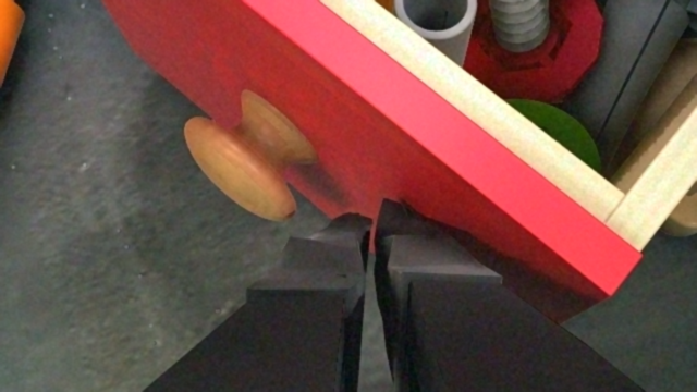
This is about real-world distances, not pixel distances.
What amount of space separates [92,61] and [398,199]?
117mm

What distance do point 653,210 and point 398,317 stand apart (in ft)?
0.112

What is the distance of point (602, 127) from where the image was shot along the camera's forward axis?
176 mm

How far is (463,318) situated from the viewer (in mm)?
92

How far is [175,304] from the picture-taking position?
19.7cm

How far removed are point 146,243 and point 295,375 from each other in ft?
0.416

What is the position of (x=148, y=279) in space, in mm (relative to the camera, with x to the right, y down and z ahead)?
(-47, 20, 199)

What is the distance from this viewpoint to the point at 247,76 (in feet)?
0.450

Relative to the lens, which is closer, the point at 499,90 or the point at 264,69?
the point at 264,69

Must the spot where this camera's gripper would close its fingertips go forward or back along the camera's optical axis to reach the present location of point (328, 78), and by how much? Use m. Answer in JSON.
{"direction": "back", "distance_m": 0.027}

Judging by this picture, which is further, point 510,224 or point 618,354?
point 618,354

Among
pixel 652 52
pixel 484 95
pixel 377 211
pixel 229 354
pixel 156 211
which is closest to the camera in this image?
pixel 229 354

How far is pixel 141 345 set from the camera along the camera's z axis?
194mm

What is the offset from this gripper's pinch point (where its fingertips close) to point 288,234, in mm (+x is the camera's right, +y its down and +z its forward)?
(-18, 4, 68)

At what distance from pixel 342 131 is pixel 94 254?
10.1 cm

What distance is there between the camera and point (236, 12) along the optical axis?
0.112 metres

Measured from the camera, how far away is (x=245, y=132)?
143 millimetres

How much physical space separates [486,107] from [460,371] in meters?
0.038

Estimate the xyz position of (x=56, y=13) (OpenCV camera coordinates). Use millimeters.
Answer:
(-76, -47, 218)

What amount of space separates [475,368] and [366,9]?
0.051 m

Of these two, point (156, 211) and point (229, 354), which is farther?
point (156, 211)

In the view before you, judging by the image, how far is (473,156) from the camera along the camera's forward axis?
0.329 ft

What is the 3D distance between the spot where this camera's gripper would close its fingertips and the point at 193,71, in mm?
57

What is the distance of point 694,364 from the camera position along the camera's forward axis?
7.56 inches

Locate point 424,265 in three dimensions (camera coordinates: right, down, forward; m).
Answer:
(0.010, 0.009, 0.108)

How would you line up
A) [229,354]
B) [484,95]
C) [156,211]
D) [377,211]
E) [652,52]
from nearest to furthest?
[229,354] → [484,95] → [377,211] → [652,52] → [156,211]

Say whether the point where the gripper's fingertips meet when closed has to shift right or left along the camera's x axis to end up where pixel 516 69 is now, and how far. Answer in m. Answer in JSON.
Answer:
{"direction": "right", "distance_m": 0.033}
